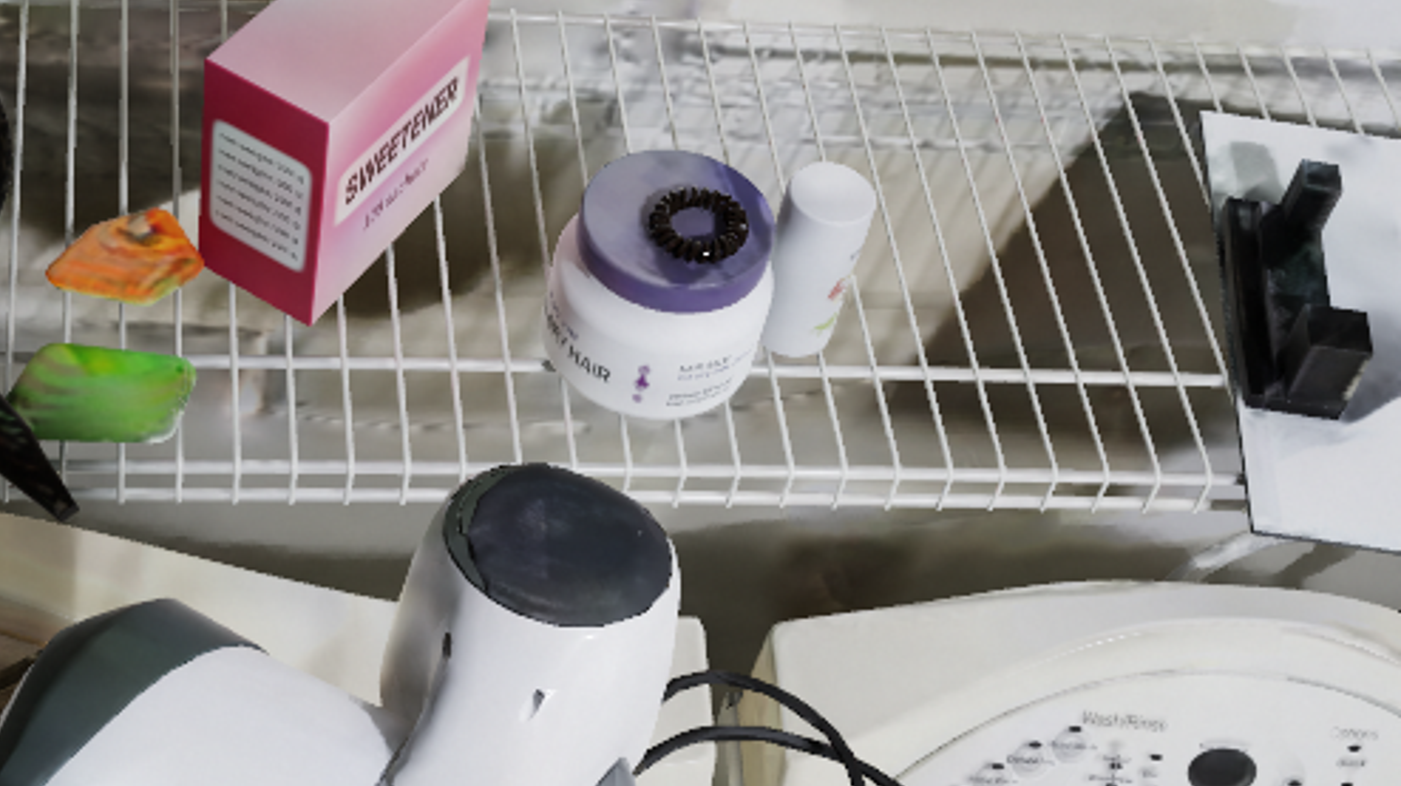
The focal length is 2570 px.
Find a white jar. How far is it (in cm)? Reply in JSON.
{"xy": [716, 356], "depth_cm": 115.9}
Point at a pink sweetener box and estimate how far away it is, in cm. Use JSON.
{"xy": [372, 80], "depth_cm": 112.5}
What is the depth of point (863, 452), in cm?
169.1
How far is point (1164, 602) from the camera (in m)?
1.363
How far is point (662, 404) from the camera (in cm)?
117.6
